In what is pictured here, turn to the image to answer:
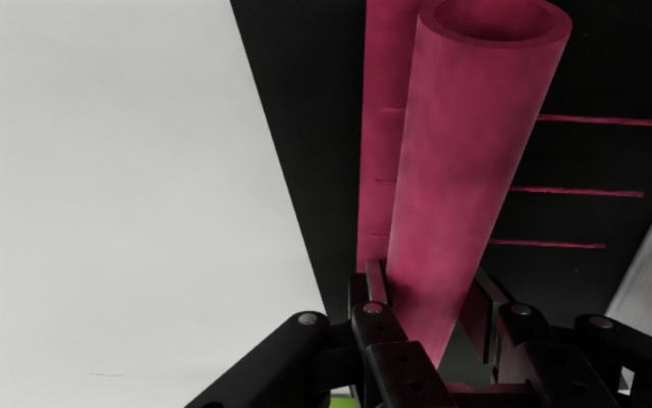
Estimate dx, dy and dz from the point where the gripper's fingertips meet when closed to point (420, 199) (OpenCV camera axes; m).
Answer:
(-0.013, -0.033, -0.058)

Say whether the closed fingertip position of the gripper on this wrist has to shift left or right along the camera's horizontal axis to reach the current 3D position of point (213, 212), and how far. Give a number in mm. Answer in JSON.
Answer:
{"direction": "left", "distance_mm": 82}

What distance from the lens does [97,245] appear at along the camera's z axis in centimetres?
18.2

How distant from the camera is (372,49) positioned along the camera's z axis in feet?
0.336

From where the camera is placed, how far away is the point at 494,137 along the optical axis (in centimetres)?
8.6

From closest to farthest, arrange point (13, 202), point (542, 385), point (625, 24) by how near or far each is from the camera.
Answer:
point (542, 385) < point (625, 24) < point (13, 202)

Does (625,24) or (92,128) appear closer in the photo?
(625,24)

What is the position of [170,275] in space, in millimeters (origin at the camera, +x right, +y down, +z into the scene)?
(-74, 34, 197)

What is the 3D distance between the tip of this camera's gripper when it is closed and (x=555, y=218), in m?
0.060

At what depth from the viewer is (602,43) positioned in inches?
4.51

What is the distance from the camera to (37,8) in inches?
4.40

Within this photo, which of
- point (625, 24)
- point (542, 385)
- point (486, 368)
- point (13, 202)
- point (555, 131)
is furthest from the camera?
point (486, 368)

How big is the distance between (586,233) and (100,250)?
208 mm

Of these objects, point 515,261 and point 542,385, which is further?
point 515,261

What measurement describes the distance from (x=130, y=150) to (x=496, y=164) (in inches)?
4.70

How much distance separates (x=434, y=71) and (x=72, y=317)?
232 mm

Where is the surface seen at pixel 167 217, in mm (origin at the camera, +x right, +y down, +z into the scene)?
(-65, 6, 169)

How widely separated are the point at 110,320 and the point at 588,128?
240 mm

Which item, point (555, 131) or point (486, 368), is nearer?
point (555, 131)

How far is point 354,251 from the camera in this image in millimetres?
179

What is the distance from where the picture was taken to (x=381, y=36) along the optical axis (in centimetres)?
10.0

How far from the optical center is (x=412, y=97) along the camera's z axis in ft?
0.304

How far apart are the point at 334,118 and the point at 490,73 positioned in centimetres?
6.3

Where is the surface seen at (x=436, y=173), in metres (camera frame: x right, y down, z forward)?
(0.026, -0.007, 0.096)

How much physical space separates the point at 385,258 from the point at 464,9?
97mm

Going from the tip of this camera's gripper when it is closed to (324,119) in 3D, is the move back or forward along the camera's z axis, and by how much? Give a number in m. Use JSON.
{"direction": "back", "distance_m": 0.030}

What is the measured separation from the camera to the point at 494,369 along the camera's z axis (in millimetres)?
124
